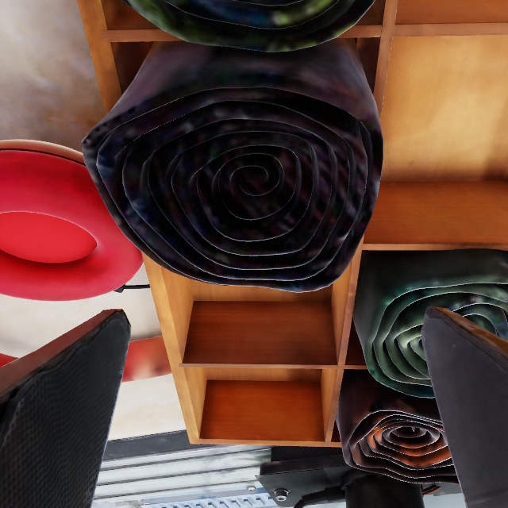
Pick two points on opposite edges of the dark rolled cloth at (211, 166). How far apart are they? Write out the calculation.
Physical size ≈ 8.9 cm
Edge pixels: (87, 169), (382, 164)
Size in the image = sqrt((382 - 87)^2 + (169 - 164)^2) = 295 px
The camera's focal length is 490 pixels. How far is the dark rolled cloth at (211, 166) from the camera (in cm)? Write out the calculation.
Distance = focal length * physical size / size in the image = 490 * 8.9 / 295 = 14.8 cm
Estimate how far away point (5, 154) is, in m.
0.174
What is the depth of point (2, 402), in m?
0.087
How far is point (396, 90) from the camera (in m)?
0.199
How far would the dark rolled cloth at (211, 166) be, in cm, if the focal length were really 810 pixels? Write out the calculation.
Distance = focal length * physical size / size in the image = 810 * 8.9 / 295 = 24.4 cm
